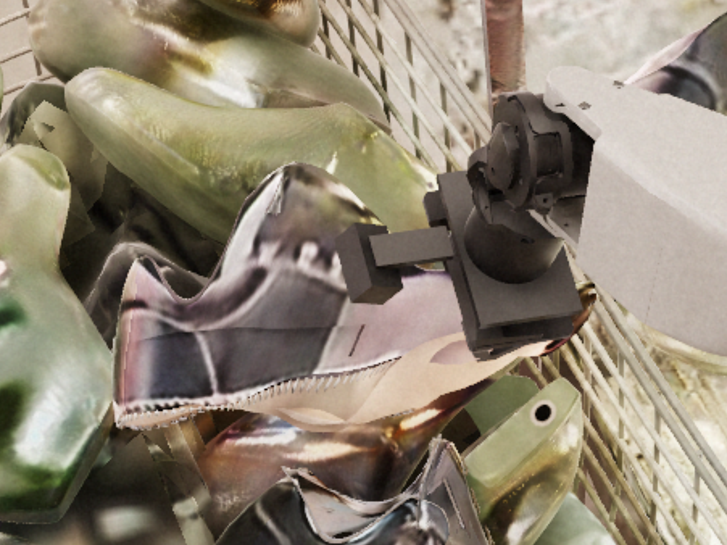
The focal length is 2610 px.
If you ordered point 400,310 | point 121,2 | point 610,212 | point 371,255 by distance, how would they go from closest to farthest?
point 610,212
point 371,255
point 400,310
point 121,2

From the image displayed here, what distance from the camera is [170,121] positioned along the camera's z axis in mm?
1812

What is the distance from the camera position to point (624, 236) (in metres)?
1.40

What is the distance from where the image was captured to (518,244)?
4.954 ft

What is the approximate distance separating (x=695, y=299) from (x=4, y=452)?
1.754 ft

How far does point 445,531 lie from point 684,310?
410 mm

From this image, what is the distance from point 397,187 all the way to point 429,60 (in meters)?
0.09

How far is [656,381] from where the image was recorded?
1.69m

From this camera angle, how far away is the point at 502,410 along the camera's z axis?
1901 millimetres

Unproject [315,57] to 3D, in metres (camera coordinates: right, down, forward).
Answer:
(-0.037, -0.163, 1.972)

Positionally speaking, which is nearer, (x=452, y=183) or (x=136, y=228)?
(x=452, y=183)

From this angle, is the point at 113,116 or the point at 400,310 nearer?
the point at 400,310

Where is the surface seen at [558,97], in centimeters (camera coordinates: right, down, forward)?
(10.6, -9.5, 142.4)

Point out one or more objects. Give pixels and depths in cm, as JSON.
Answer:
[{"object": "grey wire basket", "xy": [652, 394], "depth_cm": 168.3}]

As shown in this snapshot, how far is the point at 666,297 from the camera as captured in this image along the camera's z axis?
4.559 feet

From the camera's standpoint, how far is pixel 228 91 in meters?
1.90

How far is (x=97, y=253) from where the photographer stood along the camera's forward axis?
1.92 m

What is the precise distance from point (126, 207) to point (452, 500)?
13.29 inches
